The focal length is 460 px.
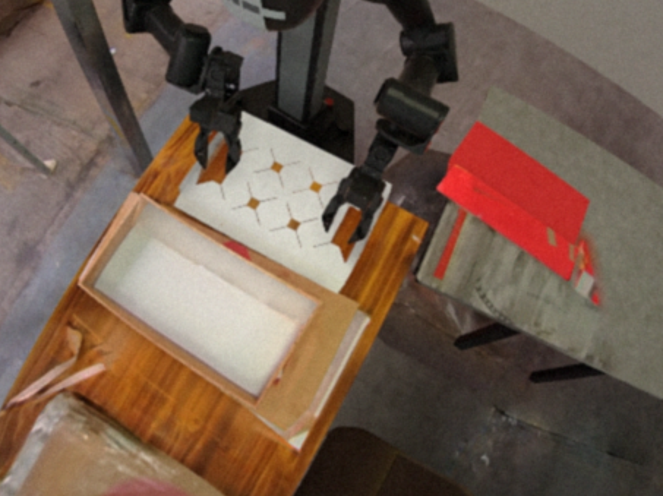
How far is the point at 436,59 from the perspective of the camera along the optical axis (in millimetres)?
898

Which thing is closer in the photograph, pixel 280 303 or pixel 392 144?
pixel 392 144

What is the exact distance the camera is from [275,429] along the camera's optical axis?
36.64 inches

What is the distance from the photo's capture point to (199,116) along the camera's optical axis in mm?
813

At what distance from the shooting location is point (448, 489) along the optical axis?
1209 millimetres

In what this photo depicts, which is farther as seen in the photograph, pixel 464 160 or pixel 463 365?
pixel 463 365

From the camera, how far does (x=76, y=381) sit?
35.33 inches

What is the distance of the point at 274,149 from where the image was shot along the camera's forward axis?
3.742ft

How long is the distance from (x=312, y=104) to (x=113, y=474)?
1250 mm

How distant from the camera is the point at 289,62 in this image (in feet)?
4.355

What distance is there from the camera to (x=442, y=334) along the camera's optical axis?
1.581 m

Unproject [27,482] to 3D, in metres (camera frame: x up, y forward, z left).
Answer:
(-0.545, 0.787, 0.686)

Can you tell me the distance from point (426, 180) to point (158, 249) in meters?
1.259

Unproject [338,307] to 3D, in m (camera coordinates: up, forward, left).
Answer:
(-0.136, 1.029, -0.017)

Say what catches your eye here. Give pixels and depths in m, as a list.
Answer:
- pink strap (88, 372): 0.908 m
- open cardboard box (174, 277): 0.999 m
- red board (469, 182): 1.185 m

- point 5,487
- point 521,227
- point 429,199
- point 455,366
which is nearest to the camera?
point 5,487

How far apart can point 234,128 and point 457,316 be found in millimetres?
1089

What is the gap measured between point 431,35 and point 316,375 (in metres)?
0.780
